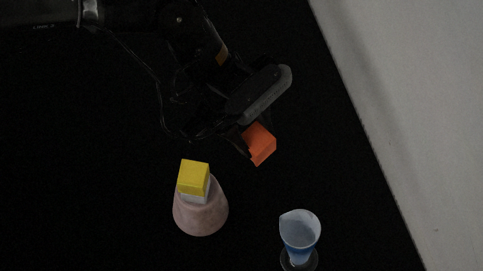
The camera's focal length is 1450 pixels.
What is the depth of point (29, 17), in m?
1.589
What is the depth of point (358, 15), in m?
1.793
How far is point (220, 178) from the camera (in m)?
1.968
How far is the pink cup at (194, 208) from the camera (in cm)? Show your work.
Real span ≈ 7.6 cm
Edge pixels: (173, 216), (226, 198)
Span in pixels = √((226 - 173)² + (216 - 198)²) = 56 px
Depth = focal length × real span / span in pixels = 1450 × 7.6 / 56 = 196.8 cm
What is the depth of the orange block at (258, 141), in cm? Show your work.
Real span ≈ 3.4 cm
Edge pixels: (249, 150), (269, 132)
Span in pixels = √((269 - 249)² + (150 - 132)²) = 27 px
Depth = focal length × real span / span in pixels = 1450 × 3.4 / 27 = 182.6 cm
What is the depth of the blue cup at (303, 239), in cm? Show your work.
Real span ≈ 4.4 cm
Edge pixels: (282, 239), (318, 239)
Span in pixels = 318 - 282 = 36 px
Depth = focal length × real span / span in pixels = 1450 × 4.4 / 36 = 177.2 cm
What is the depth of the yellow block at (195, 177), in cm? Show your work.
Real span ≈ 4.0 cm
Edge pixels: (178, 174), (208, 180)
Span in pixels = √((208 - 178)² + (180 - 174)²) = 31 px
Depth = focal length × real span / span in pixels = 1450 × 4.0 / 31 = 187.1 cm
